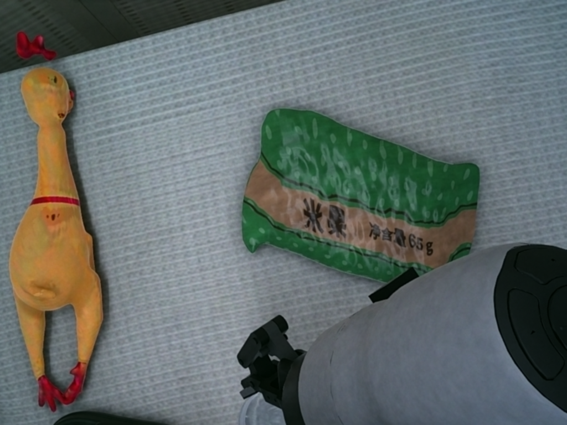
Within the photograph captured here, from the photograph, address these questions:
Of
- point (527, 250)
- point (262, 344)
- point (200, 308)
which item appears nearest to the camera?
point (527, 250)

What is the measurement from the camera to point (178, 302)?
25.33 inches

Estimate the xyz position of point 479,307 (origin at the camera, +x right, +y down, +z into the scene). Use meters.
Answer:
(0.070, 0.034, 0.241)

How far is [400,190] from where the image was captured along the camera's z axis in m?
0.608

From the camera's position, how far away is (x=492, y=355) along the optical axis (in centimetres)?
23.2

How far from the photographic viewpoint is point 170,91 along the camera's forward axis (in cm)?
66.5

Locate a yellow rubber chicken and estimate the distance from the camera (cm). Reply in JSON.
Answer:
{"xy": [45, 275], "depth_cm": 59.1}

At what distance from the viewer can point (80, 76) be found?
2.214ft

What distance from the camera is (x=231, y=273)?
0.642 meters

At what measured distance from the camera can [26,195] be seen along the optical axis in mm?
667

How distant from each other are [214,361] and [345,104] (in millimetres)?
272

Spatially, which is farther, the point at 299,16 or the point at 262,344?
the point at 299,16

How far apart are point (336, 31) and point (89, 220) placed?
0.302 meters

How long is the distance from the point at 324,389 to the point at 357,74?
1.252 ft

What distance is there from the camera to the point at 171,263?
64.8 centimetres

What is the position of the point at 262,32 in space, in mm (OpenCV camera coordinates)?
(-20, -176, 663)

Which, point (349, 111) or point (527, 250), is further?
point (349, 111)

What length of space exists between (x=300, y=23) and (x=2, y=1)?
40.8cm
